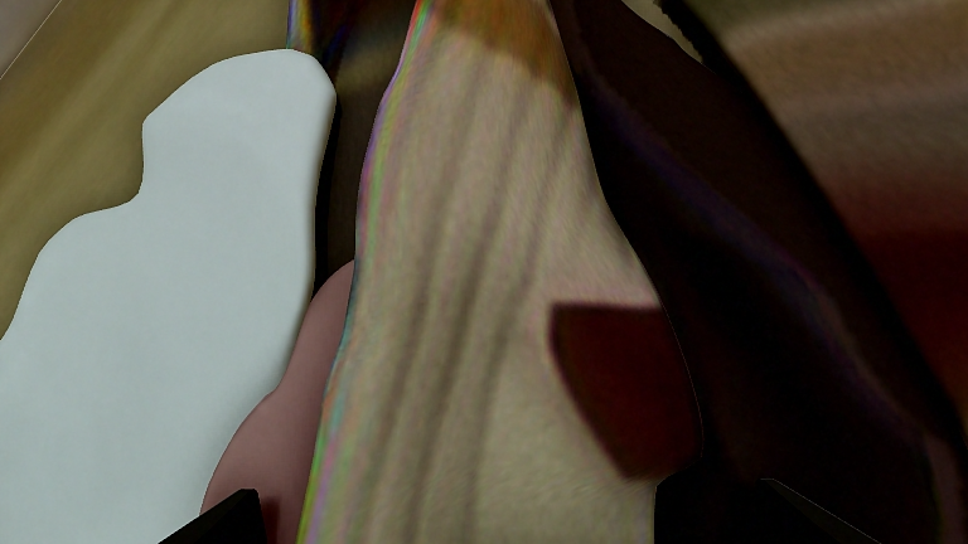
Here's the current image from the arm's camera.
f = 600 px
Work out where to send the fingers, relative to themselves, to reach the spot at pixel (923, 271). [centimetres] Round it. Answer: 8cm right, 4cm up, 2cm forward.
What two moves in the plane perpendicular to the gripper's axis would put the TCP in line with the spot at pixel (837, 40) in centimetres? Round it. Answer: 7cm right, 8cm up.
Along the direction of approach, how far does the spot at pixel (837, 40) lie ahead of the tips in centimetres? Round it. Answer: 5cm.
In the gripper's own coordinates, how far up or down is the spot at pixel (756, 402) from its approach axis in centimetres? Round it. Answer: 1cm up.
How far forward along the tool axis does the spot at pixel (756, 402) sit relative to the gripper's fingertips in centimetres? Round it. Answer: 2cm.
